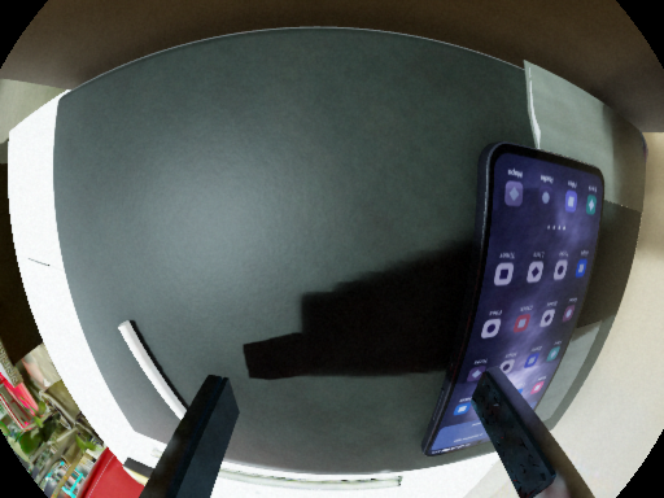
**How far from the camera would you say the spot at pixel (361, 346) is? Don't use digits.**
Ninety-seven millimetres

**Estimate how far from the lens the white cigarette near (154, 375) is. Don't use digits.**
One hundred millimetres

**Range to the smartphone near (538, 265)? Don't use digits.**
Seventy-nine millimetres

